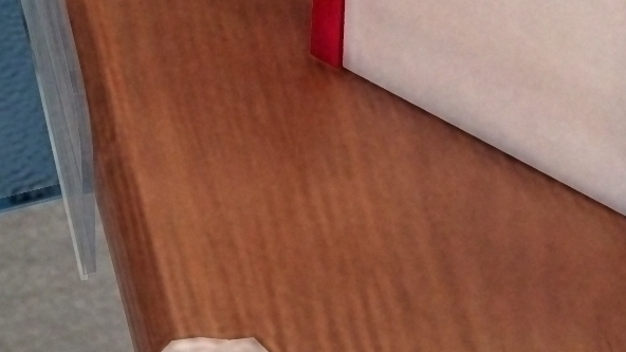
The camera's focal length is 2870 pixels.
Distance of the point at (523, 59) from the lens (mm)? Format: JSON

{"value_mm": 657}

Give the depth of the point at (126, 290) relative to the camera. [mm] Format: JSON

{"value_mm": 665}

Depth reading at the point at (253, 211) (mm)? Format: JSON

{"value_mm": 669}

